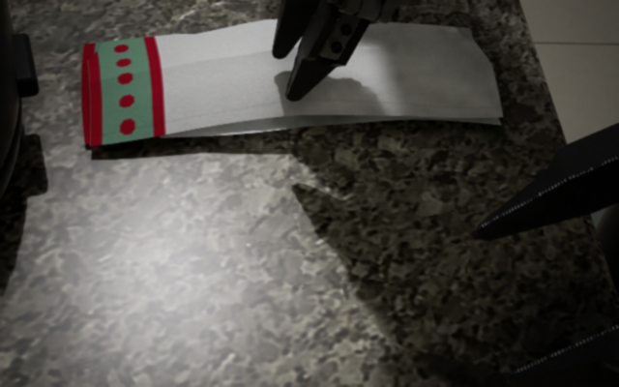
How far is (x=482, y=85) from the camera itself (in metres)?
0.529

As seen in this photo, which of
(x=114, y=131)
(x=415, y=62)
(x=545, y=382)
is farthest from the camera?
(x=415, y=62)

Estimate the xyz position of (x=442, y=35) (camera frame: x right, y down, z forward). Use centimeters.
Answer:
(7.5, -9.0, 55.0)

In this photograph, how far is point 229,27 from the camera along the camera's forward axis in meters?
0.534

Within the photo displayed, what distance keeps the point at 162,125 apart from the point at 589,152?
0.839ft

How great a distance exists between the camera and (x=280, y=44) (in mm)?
489

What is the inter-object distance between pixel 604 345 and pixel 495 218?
0.196ft

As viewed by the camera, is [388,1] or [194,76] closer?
[388,1]

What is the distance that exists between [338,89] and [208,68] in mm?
68

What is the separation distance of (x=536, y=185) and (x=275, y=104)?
0.222 meters

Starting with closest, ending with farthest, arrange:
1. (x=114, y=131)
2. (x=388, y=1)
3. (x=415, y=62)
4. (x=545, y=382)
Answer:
(x=545, y=382)
(x=388, y=1)
(x=114, y=131)
(x=415, y=62)

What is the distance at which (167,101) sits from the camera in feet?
1.621

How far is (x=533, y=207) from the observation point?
0.299 m

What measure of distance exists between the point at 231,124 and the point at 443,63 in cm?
12.1

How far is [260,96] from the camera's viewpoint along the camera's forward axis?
497mm

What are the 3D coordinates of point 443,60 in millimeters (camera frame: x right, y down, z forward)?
(73, -72, 529)

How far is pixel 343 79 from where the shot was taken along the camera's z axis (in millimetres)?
502

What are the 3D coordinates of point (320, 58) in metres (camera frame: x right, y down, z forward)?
(0.005, -0.063, 0.451)

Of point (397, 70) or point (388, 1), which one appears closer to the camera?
point (388, 1)

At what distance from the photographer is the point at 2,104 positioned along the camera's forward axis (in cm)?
42.6

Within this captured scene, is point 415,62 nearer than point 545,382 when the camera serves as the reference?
No

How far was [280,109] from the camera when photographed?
498 mm

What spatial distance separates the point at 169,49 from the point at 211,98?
46 mm
